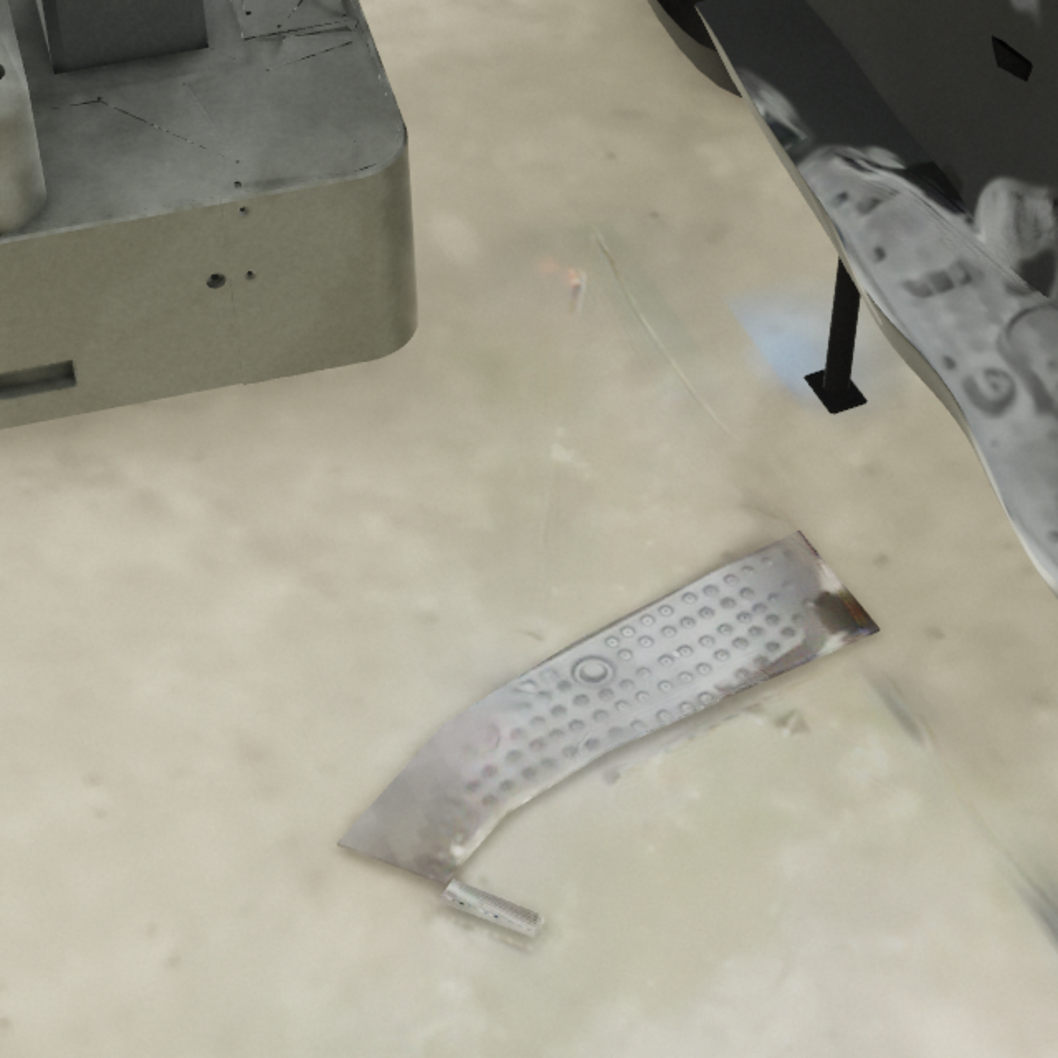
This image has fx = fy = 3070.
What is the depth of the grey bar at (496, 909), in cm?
213.4
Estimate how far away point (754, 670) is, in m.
2.27
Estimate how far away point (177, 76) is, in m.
2.37
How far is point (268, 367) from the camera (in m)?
2.40
